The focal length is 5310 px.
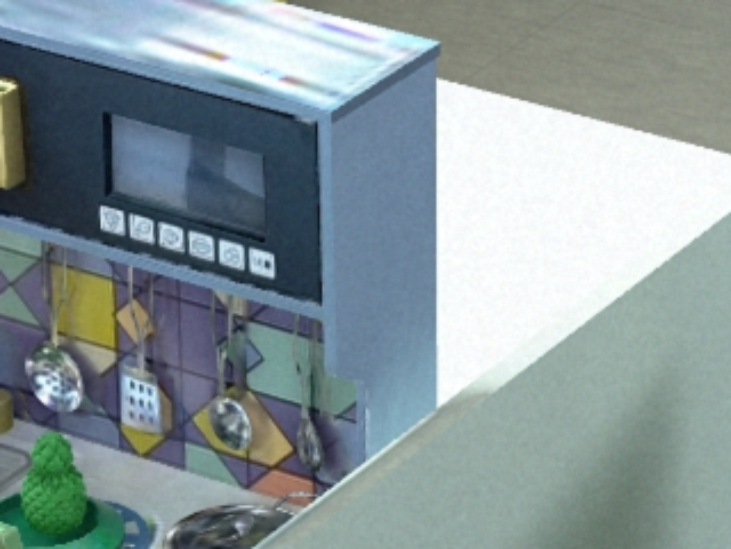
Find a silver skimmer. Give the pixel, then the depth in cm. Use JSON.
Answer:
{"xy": [51, 390], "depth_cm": 350.7}

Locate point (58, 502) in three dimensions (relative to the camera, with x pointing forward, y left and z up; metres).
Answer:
(3.379, 0.195, -0.144)

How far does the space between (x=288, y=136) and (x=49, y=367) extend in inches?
15.22

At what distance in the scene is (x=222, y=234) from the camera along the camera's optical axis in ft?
10.638

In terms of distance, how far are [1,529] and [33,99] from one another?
27.7cm

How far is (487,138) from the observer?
4.609 metres

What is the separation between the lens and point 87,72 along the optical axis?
3.251 meters

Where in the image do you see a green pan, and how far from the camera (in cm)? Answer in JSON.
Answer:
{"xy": [99, 540], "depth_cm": 338.2}

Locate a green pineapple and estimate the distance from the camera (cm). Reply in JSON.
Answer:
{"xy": [51, 483], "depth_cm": 338.0}

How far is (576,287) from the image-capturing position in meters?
4.354

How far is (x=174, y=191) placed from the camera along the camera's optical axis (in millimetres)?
3263

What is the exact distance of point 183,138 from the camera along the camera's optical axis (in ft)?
10.636

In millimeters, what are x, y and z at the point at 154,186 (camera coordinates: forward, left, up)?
(3271, 130, 54)

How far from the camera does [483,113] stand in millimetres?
4655

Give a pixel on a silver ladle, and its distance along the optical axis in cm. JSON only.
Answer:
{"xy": [238, 422], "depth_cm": 343.4}

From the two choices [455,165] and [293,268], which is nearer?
[293,268]

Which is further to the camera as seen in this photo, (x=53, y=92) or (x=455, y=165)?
(x=455, y=165)

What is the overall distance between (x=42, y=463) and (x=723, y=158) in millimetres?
1315

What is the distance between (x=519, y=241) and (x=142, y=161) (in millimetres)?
1193

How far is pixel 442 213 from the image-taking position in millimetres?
4478

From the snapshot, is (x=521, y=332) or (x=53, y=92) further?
(x=521, y=332)

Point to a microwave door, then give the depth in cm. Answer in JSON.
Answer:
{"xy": [183, 184], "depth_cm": 325.7}
